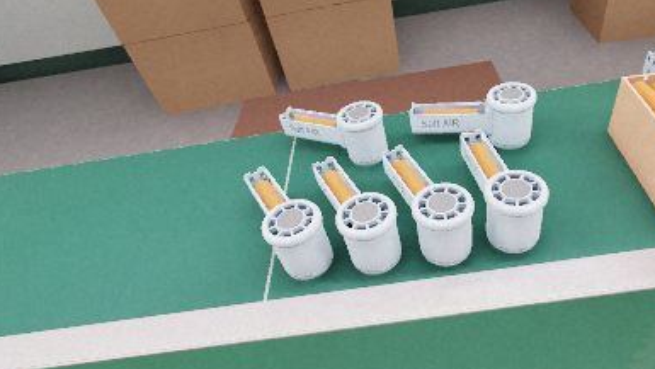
measured depth of the appliance at [310, 242] (centimetres): 38.3
camera depth of the spot at [102, 162] (centimetres): 69.0
depth of the spot at [591, 153] (centimetres): 44.0
Euclidean distance the spot at [102, 162] to the appliance at [310, 242] (centimetres): 44.4
depth at the spot at [467, 196] (centimetres): 35.4
